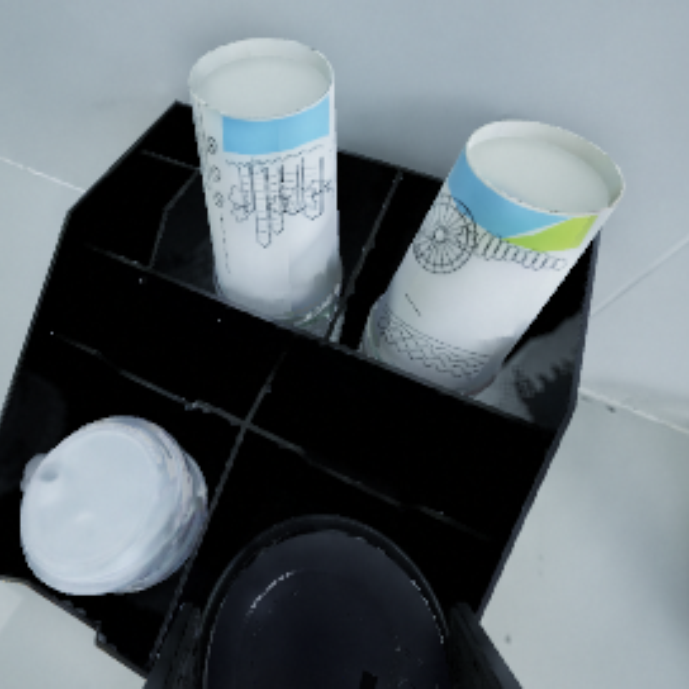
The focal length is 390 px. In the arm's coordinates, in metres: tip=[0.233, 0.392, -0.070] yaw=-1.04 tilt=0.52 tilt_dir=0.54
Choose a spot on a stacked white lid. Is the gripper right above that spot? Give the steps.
Stacked white lid: at (79, 487)
Spot straight below the gripper: (322, 629)
Error right in the image ≈ -0.128 m
Error up in the image ≈ 0.053 m
Image right, in the arm's axes = (cos(yaw), sin(yaw)) = (cos(-1.04), sin(-1.04)) = (0.506, -0.862)
Image up, in the arm's axes = (-sin(yaw), cos(yaw)) = (0.862, 0.506)
Move = error right × image right + error up × image up = -0.128 × (0.506, -0.862) + 0.053 × (0.862, 0.506) = (-0.019, 0.137) m
Target = tip + move = (0.233, 0.392) + (-0.019, 0.137) = (0.214, 0.529) m
Distance to move = √((-0.019)² + 0.137²) = 0.138 m
Lined up (within 0.02 m)? 0.138 ≥ 0.02, so no
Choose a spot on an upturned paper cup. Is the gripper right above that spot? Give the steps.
Upturned paper cup: at (272, 269)
Spot straight below the gripper: (322, 629)
Error right in the image ≈ -0.023 m
Error up in the image ≈ 0.152 m
Image right, in the arm's axes = (cos(yaw), sin(yaw)) = (cos(-1.04), sin(-1.04)) = (0.506, -0.862)
Image up, in the arm's axes = (-sin(yaw), cos(yaw)) = (0.862, 0.506)
Move = error right × image right + error up × image up = -0.023 × (0.506, -0.862) + 0.152 × (0.862, 0.506) = (0.119, 0.097) m
Target = tip + move = (0.233, 0.392) + (0.119, 0.097) = (0.352, 0.489) m
Distance to move = √(0.119² + 0.097²) = 0.154 m
Lined up (within 0.02 m)? 0.154 ≥ 0.02, so no
